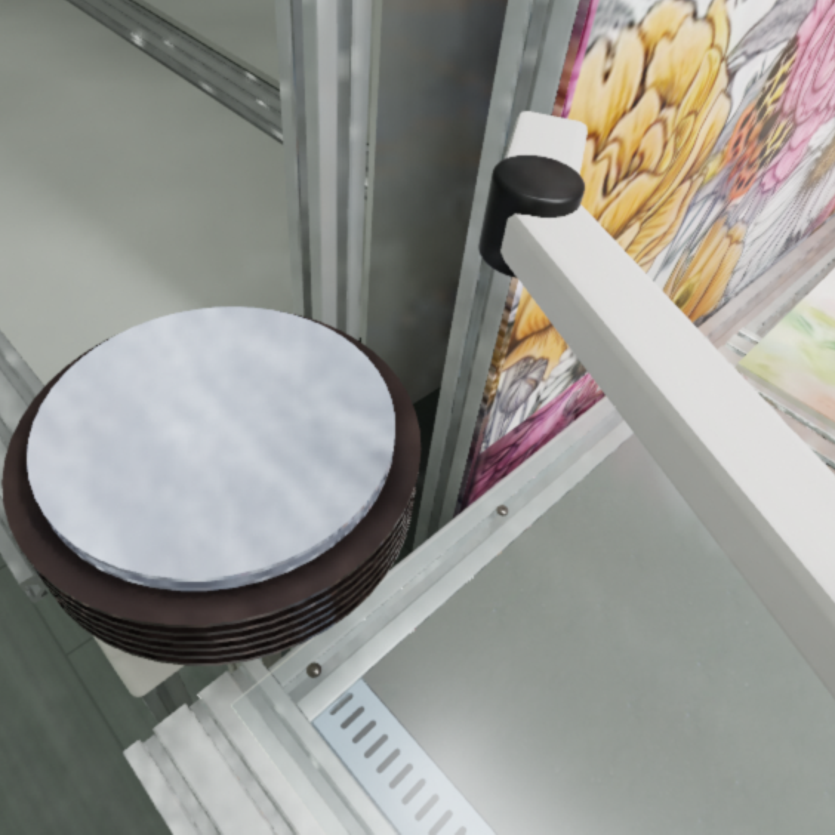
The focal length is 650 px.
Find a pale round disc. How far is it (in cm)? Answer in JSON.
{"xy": [166, 407], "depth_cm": 35.8}
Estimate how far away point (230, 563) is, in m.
0.29
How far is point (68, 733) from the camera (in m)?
1.06
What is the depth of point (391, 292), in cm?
53.4
